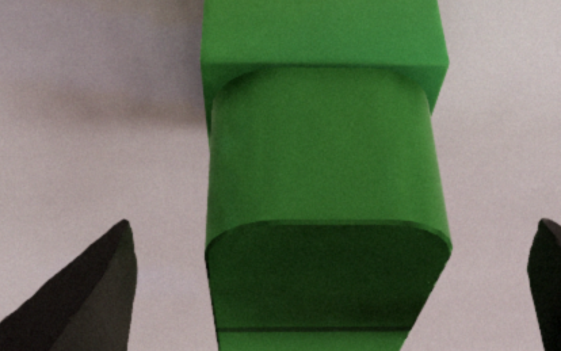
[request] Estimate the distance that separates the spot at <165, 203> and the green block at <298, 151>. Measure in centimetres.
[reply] 11.0
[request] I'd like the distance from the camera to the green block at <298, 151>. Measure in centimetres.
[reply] 7.2
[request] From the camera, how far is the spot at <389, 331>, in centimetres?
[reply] 9.4
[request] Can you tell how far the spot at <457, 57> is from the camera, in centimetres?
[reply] 13.2
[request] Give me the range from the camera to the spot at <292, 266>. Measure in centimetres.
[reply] 7.6
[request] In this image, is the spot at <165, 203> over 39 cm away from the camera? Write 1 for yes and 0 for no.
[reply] 0
